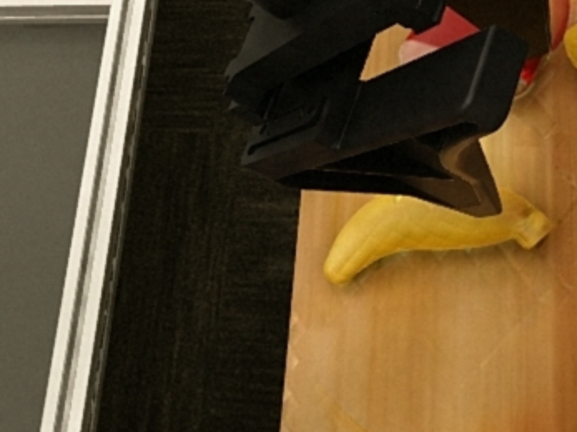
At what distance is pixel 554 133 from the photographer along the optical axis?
42.4cm

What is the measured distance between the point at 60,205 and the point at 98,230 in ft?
0.14

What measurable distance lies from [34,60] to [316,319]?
227 mm

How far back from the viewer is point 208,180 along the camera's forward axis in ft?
3.49

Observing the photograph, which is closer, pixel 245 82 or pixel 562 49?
pixel 245 82

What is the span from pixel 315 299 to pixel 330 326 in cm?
1.4

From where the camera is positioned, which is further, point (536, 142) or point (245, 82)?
point (536, 142)

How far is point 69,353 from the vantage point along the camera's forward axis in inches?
16.90

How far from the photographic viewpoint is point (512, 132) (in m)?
0.43

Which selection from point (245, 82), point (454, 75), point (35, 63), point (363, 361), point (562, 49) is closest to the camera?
point (454, 75)

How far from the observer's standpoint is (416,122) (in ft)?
0.64

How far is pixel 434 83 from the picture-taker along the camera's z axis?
0.20 metres

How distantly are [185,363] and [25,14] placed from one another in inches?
21.90

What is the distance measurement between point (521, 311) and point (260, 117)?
0.19 m

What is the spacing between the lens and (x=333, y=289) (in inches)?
16.35

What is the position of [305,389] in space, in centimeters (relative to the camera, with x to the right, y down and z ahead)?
(0.7, 7.6, 40.2)

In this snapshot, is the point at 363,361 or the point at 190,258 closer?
the point at 363,361

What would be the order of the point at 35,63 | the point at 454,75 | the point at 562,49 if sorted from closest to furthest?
the point at 454,75, the point at 562,49, the point at 35,63

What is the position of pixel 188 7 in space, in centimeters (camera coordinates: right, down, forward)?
(-12.7, -26.6, 115.0)

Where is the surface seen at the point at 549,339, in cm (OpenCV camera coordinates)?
(11.1, 5.3, 39.3)

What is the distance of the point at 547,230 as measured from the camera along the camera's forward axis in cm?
39.6

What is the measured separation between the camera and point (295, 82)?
26.2 cm

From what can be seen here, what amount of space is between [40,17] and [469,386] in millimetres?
308
